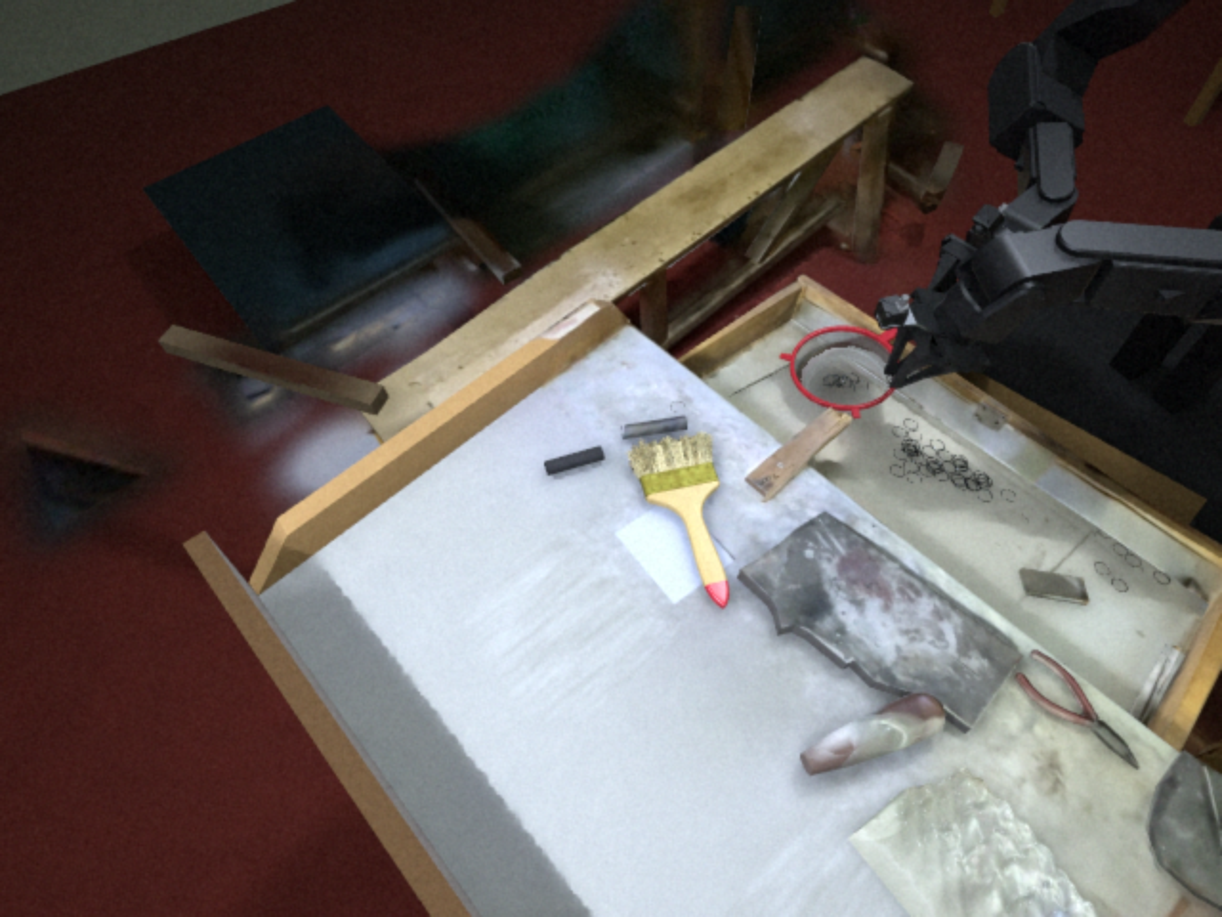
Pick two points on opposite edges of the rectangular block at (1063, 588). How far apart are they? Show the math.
Real size ≈ 7.5 cm
Edges: (1021, 581), (1087, 592)
Apparent size = sqrt((1087 - 1021)^2 + (592 - 581)^2) = 67 px
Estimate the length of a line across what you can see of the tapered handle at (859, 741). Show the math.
Real size ≈ 12.6 cm
Edges: (804, 766), (942, 705)
Apparent size = sqrt((942 - 804)^2 + (766 - 705)^2) = 151 px
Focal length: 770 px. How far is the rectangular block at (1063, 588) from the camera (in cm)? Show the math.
Depth = focal length * real size / apparent size = 770 * 7.5 / 67 = 86.2 cm
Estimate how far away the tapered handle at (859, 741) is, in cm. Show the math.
Depth = focal length * real size / apparent size = 770 * 12.6 / 151 = 64.3 cm
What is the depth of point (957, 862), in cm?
57.7
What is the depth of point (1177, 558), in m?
0.867
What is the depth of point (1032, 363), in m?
1.489
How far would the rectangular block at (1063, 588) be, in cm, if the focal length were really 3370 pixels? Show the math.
Depth = focal length * real size / apparent size = 3370 * 7.5 / 67 = 377.2 cm
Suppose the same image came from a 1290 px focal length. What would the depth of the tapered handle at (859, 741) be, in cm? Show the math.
Depth = focal length * real size / apparent size = 1290 * 12.6 / 151 = 107.6 cm
